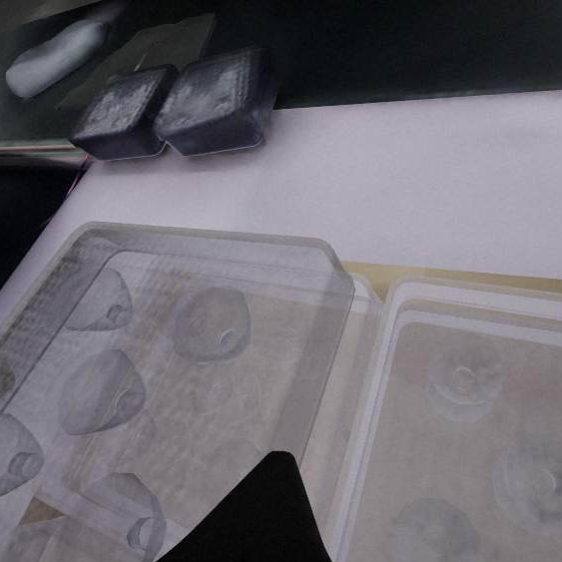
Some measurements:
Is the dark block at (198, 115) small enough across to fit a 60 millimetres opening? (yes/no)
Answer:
no
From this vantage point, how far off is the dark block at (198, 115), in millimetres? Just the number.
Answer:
338
